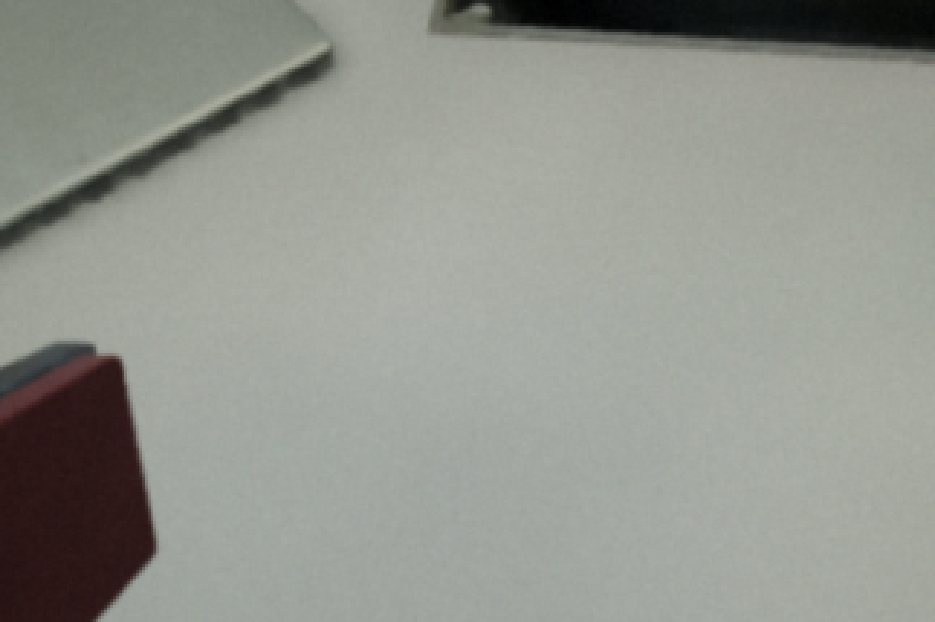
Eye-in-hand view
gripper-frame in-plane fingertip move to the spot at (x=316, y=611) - left by 13cm, down by 22cm
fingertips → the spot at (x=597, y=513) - 38cm
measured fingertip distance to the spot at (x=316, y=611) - 39cm
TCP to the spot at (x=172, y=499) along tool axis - 34cm
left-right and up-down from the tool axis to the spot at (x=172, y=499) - left by 22cm, down by 18cm
